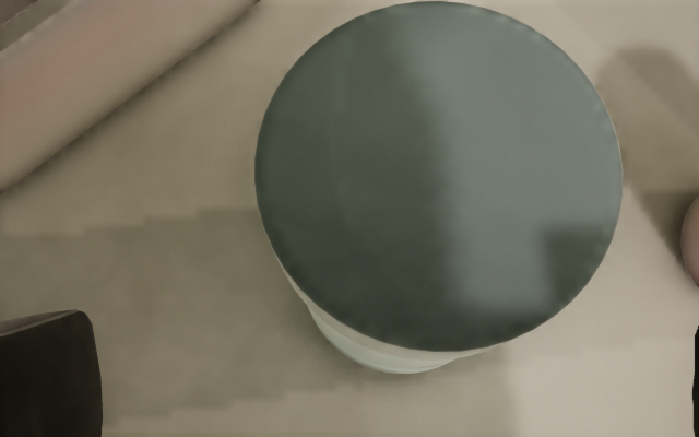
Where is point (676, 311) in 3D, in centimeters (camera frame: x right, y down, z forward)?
(6.6, 1.9, 14.7)

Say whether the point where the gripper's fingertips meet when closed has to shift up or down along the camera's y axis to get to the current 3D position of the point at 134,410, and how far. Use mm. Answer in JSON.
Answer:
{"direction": "down", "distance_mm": 23}

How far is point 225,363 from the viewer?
0.145m

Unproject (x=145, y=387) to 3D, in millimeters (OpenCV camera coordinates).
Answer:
(-40, 33, 144)

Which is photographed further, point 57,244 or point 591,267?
point 57,244

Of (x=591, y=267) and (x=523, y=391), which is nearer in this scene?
(x=591, y=267)

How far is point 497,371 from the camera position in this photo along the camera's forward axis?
14.4 cm

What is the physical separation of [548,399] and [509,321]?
7.4 centimetres

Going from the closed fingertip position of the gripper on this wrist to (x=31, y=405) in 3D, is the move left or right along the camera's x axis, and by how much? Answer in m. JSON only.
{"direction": "left", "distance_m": 0.030}

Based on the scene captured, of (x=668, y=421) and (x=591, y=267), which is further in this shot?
(x=668, y=421)

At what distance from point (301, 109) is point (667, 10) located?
0.386 feet

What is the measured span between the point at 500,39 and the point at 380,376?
0.261ft

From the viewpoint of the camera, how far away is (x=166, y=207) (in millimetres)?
153

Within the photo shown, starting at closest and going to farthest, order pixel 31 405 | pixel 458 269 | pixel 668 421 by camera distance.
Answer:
pixel 31 405
pixel 458 269
pixel 668 421

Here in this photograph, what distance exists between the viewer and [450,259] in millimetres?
79

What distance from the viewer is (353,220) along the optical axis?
8.0 centimetres

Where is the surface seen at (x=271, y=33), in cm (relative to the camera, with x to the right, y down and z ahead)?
(-1.8, -4.2, 16.4)

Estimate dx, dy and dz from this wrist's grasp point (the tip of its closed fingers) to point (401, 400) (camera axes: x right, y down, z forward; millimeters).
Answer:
(5, 21, 69)

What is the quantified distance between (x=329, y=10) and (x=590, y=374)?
9.6cm

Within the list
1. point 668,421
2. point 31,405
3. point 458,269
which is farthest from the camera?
point 668,421

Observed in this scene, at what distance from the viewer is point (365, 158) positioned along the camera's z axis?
8.2 centimetres

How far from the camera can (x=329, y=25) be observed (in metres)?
0.164

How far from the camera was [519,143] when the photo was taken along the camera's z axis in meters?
0.082

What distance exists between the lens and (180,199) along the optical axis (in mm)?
154

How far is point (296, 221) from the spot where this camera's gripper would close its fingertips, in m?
0.018

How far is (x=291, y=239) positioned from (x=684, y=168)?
0.358ft
